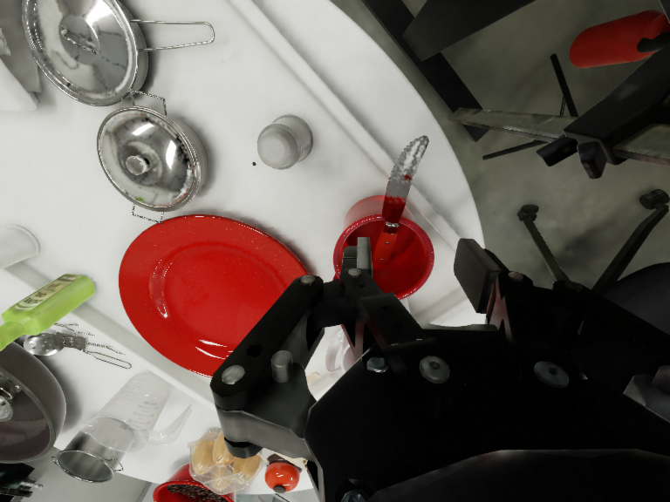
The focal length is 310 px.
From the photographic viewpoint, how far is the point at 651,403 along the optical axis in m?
0.077

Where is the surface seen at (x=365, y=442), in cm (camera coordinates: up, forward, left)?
(-4.0, 6.4, -0.6)

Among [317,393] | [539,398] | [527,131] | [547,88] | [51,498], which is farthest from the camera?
[51,498]

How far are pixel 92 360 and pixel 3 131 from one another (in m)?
0.348

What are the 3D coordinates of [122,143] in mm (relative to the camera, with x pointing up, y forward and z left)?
(97, 278, 191)

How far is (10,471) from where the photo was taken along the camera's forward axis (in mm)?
974

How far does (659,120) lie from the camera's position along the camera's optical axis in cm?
14.7

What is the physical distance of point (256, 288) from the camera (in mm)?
396

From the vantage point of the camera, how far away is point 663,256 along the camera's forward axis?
43.61 inches

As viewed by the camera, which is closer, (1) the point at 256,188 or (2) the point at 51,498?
(1) the point at 256,188

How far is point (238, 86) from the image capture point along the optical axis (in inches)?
11.58

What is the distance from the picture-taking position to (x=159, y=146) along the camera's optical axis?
0.909 ft

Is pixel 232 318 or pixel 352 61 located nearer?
pixel 352 61

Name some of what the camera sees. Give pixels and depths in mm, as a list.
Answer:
- knife (408,159): 183 mm
- steel pot (195,142): 303 mm

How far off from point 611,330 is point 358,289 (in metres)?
0.079

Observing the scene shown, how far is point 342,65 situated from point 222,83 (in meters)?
0.115

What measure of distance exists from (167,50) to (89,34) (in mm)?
57

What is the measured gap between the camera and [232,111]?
0.999 ft
